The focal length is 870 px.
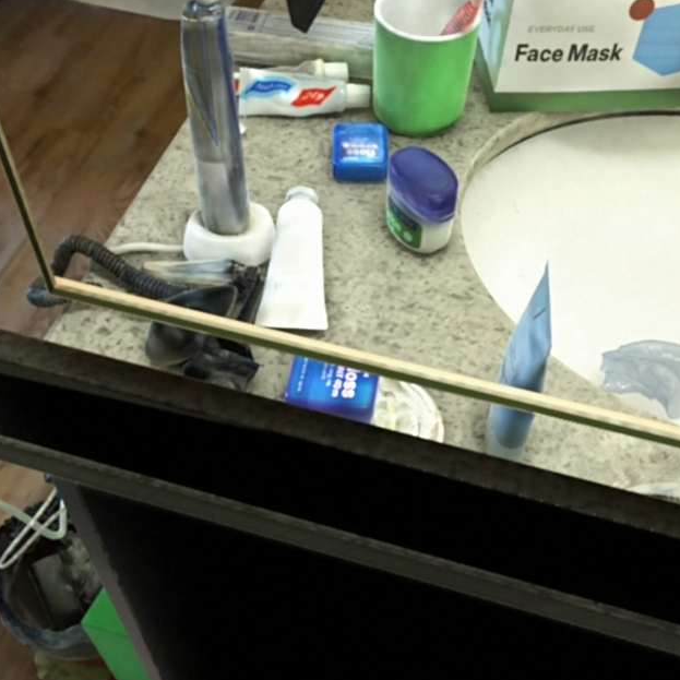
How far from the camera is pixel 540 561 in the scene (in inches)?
16.76

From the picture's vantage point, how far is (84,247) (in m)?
0.569

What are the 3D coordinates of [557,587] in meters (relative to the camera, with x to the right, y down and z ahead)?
(0.111, 0.126, 0.442)

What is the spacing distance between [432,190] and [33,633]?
77.7cm

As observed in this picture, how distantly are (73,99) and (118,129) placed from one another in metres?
0.167

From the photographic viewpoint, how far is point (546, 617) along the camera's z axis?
47.7 cm

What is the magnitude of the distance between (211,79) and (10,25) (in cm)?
210.5

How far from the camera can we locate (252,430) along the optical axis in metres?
0.411

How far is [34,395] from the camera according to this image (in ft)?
1.471

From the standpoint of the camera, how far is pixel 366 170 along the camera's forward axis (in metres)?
0.635

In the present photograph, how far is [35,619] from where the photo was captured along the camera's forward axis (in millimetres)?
1185

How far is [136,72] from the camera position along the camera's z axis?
219.0cm

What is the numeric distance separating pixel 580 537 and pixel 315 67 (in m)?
0.445

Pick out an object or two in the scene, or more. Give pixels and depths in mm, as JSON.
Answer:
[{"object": "blue floss box", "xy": [365, 151], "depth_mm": 642}, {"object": "toothpaste tube", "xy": [297, 100], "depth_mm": 685}, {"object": "light blue tube", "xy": [514, 370], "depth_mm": 434}]

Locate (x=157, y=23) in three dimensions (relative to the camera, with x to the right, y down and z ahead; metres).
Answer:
(-0.480, -0.830, 2.329)

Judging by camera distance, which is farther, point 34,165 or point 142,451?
point 34,165

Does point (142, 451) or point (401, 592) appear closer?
point (142, 451)

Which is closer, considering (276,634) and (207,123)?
(207,123)
